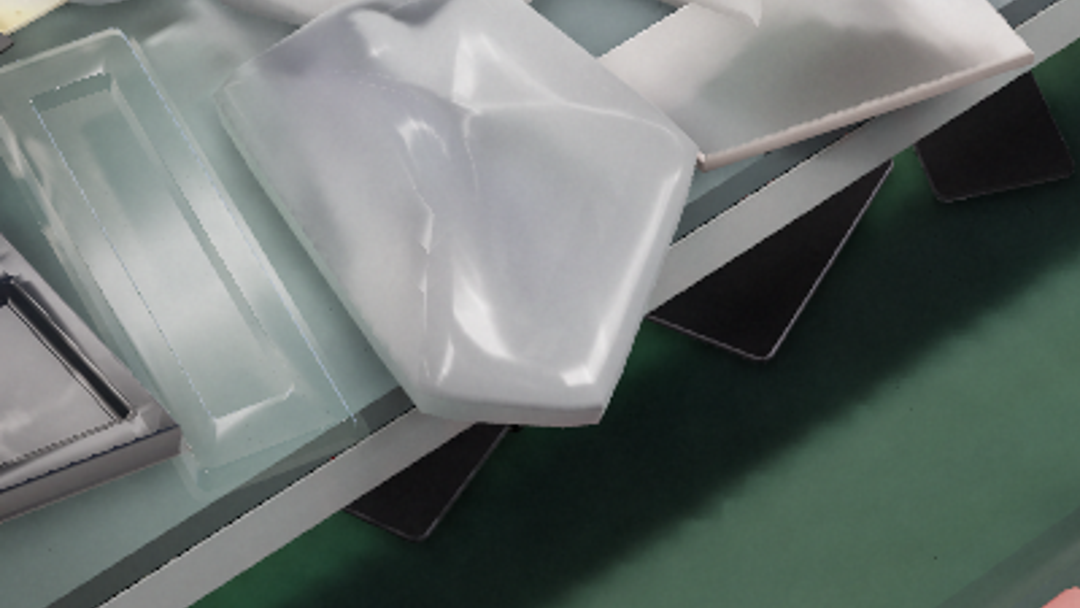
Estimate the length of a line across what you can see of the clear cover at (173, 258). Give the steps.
Real size ~ 7.9 cm
Edge pixels: (86, 307), (242, 220)
Size in the image = sqrt((242 - 86)**2 + (307 - 220)**2) = 179 px
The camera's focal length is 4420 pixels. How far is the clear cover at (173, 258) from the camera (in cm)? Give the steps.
Depth = focal length * real size / size in the image = 4420 * 7.9 / 179 = 195.1 cm
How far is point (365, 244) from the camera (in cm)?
183.7
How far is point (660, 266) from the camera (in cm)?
185.7
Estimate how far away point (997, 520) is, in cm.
237.9
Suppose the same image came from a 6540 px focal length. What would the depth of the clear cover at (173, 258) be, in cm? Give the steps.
Depth = focal length * real size / size in the image = 6540 * 7.9 / 179 = 288.6 cm
